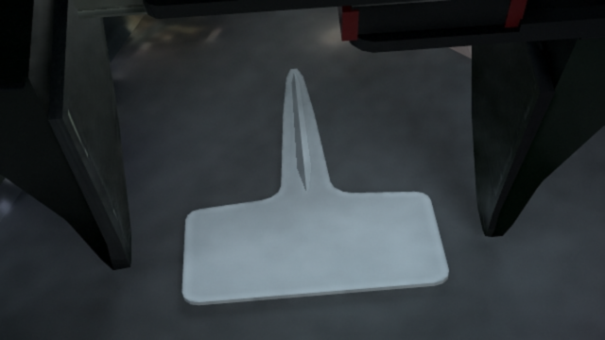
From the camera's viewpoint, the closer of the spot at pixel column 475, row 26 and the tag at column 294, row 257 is the spot at pixel column 475, row 26.
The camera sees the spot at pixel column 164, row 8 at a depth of 16.1cm.
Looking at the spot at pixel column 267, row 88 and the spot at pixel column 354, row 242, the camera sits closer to the spot at pixel column 354, row 242.
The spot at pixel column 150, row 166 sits 27.9cm from the camera.
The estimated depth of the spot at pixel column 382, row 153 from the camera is 27.7cm.
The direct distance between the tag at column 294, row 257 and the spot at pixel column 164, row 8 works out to 9.8cm.
